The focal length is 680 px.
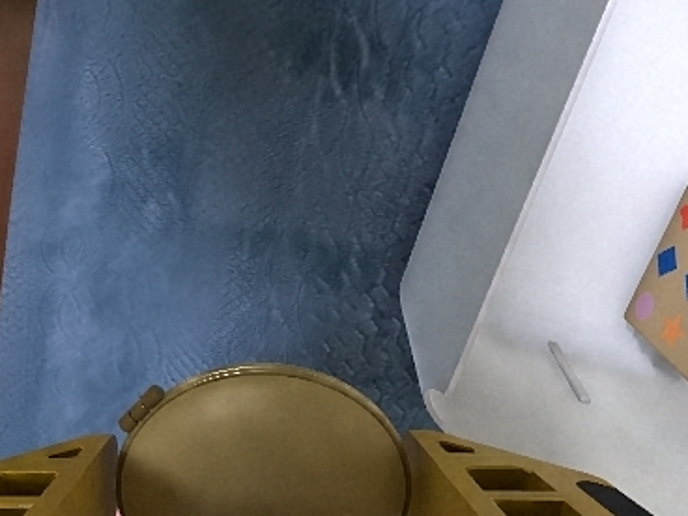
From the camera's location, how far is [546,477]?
0.117 meters

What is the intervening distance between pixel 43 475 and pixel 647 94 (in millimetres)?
219

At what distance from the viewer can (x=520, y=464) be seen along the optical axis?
0.122 m

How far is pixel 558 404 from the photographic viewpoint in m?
0.238

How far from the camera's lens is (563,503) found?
0.109 metres

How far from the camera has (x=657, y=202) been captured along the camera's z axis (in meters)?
0.257

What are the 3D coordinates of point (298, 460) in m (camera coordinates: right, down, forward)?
(-0.008, 0.036, 0.122)

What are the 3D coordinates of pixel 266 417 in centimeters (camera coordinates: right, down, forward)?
(-1.4, 2.8, 12.0)

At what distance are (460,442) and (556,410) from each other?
11.3 cm

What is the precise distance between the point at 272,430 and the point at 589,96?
174mm

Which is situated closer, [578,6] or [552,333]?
[578,6]

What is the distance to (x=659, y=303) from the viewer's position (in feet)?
0.833

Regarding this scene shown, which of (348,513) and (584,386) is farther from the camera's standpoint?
(584,386)

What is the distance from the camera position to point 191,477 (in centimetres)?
12.1

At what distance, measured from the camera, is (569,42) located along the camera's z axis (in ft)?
0.511

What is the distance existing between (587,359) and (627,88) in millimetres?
101

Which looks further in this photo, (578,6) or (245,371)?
(578,6)
